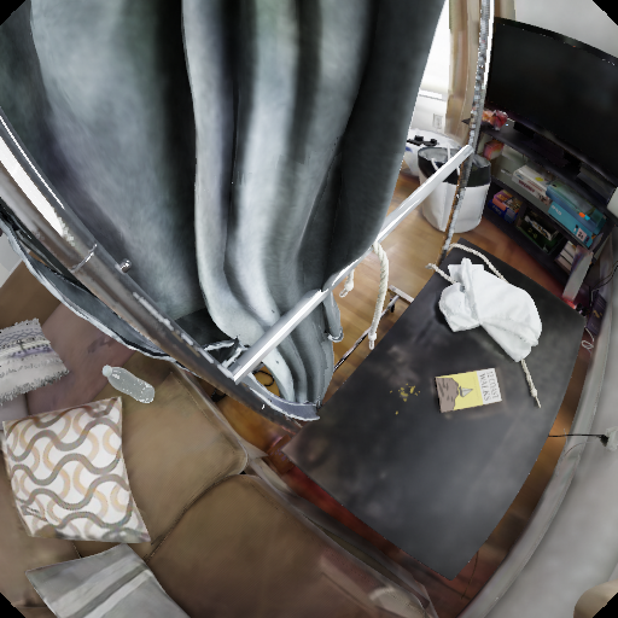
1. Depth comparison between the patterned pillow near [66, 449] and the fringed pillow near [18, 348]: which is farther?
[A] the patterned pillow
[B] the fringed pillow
B
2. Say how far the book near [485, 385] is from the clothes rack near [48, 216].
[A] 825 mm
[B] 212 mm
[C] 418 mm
A
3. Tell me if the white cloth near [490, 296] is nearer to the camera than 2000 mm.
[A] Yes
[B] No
A
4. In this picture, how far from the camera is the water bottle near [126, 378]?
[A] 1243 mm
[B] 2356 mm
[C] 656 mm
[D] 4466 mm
C
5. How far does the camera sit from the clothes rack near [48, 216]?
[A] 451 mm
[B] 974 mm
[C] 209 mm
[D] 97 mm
D
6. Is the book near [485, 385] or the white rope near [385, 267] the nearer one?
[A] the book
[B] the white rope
B
